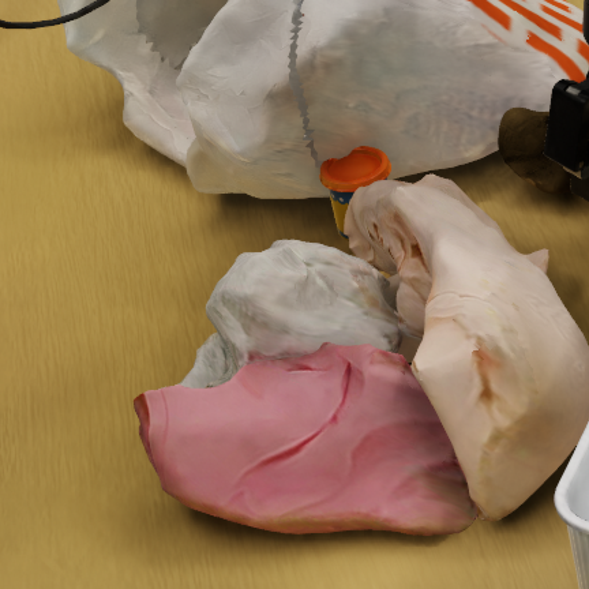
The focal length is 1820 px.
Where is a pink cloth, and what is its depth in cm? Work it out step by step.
Position in the image: (327, 434)
Edges: (305, 532), (307, 354)
Span in the image = √((307 - 305)² + (532 - 354)²) = 178 px
Real span ≈ 11.2 cm
Depth = focal length × real span / span in the image = 1820 × 11.2 / 178 = 114.5 cm
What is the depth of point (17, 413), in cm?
127.1
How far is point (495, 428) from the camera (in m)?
1.052
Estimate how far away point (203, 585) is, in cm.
109.9
